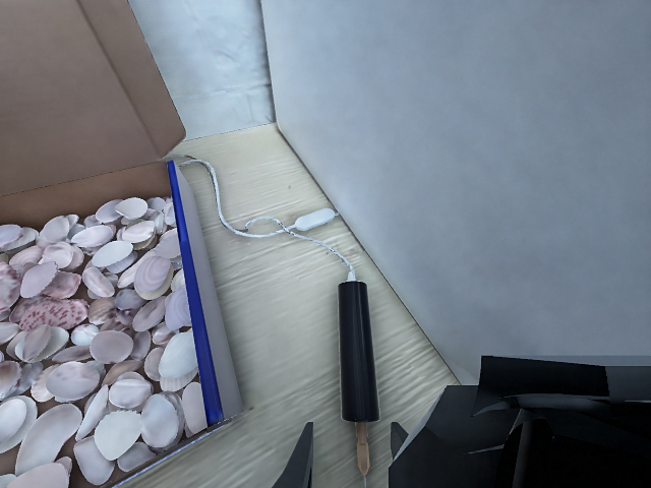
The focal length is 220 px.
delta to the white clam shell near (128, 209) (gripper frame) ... 19.2 centimetres left, 11.1 centimetres up, 10.9 centimetres forward
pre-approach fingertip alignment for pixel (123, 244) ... 18.0 centimetres left, 8.2 centimetres up
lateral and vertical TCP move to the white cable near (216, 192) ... 12.5 centimetres left, 13.0 centimetres up
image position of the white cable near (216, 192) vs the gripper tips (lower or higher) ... higher
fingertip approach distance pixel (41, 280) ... 6.1 centimetres
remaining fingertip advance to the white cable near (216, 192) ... 13.8 centimetres
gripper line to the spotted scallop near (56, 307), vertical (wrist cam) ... 4.1 centimetres up
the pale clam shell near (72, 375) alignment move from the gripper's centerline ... 16.4 centimetres left, 1.1 centimetres up
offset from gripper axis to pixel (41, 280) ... 21.9 centimetres left, 6.0 centimetres up
